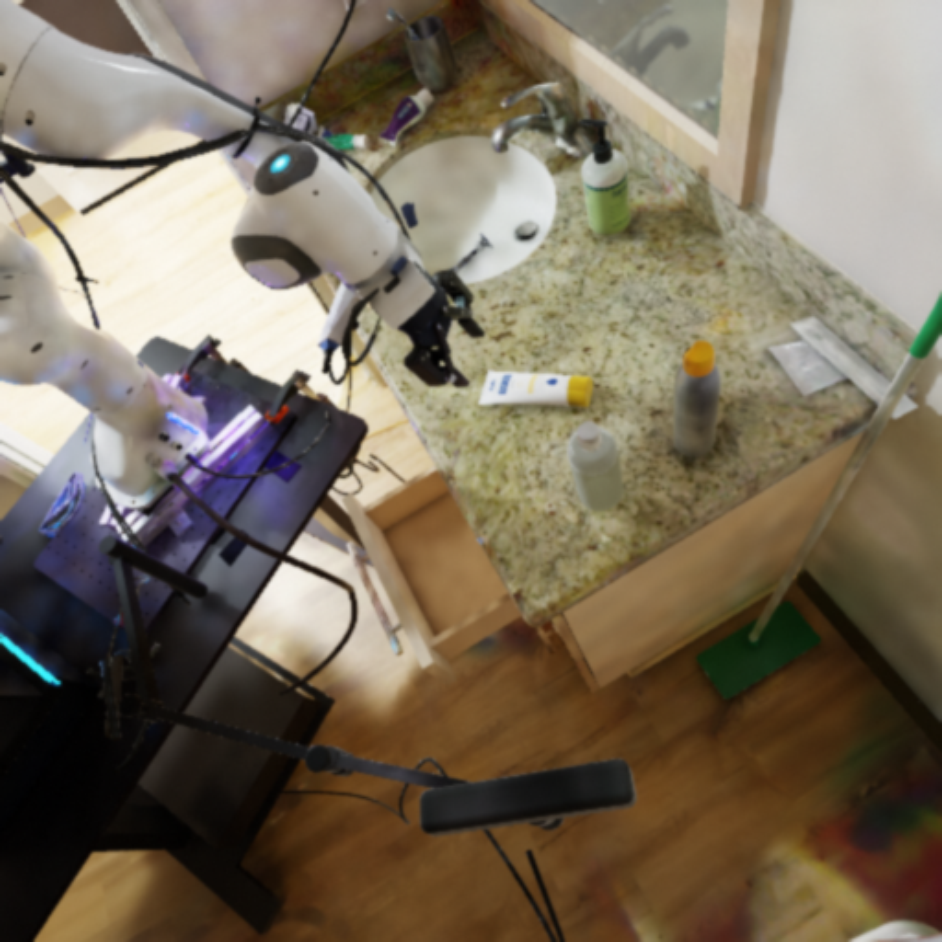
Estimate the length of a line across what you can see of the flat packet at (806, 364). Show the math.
Real size ~ 5.1 cm
Endpoints: (790, 377), (820, 354)
Size in pixels = sqrt((820 - 790)**2 + (377 - 354)**2) = 38 px
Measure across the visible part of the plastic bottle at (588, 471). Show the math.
Real size ~ 5.7 cm
Endpoints: (572, 474), (619, 467)
Size in pixels = sqrt((619 - 572)**2 + (474 - 467)**2) = 48 px
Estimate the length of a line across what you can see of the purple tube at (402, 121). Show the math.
Real size ~ 10.9 cm
Endpoints: (388, 143), (419, 97)
Size in pixels = sqrt((419 - 388)**2 + (143 - 97)**2) = 55 px
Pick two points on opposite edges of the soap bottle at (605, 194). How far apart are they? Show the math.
Real size ~ 17.9 cm
Endpoints: (601, 119), (608, 235)
Size in pixels = sqrt((608 - 601)**2 + (235 - 119)**2) = 116 px
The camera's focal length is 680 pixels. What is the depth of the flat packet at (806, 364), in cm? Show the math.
Depth = focal length * real size / size in pixels = 680 * 5.1 / 38 = 91.3 cm
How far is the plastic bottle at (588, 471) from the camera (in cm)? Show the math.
Depth = focal length * real size / size in pixels = 680 * 5.7 / 48 = 80.8 cm
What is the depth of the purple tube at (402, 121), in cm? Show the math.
Depth = focal length * real size / size in pixels = 680 * 10.9 / 55 = 134.8 cm
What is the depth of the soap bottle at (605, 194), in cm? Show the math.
Depth = focal length * real size / size in pixels = 680 * 17.9 / 116 = 104.9 cm
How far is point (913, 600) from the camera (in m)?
1.15
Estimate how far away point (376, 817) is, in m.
1.57
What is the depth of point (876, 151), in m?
0.71
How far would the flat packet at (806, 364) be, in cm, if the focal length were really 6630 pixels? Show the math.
Depth = focal length * real size / size in pixels = 6630 * 5.1 / 38 = 889.8 cm
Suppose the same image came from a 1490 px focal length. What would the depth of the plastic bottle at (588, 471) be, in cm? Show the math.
Depth = focal length * real size / size in pixels = 1490 * 5.7 / 48 = 176.9 cm
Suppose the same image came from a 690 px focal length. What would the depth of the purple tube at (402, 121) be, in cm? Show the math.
Depth = focal length * real size / size in pixels = 690 * 10.9 / 55 = 136.7 cm
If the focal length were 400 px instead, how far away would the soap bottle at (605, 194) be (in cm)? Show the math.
Depth = focal length * real size / size in pixels = 400 * 17.9 / 116 = 61.7 cm
